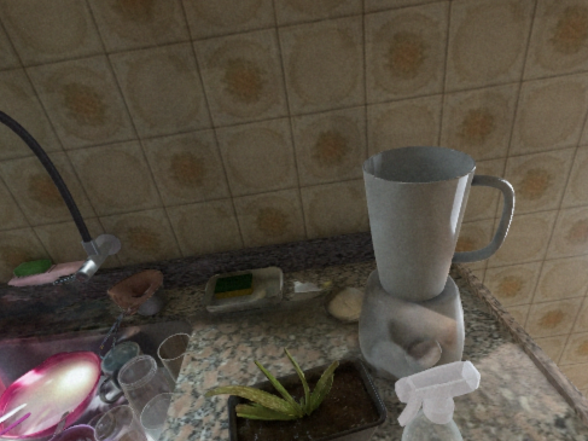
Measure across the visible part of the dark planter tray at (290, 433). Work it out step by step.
Real size ≈ 20.2 cm
Opposite edges: (228, 432), (370, 376)
Apparent size = √((370 - 228)² + (432 - 376)²) = 153 px
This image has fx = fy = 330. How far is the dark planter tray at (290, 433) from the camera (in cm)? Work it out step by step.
Depth = focal length × real size / apparent size = 330 × 20.2 / 153 = 43.6 cm
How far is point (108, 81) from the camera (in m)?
0.601
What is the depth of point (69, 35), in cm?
56.3
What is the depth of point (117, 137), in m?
0.650
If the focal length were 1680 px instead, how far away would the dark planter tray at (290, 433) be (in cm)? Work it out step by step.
Depth = focal length × real size / apparent size = 1680 × 20.2 / 153 = 221.8 cm
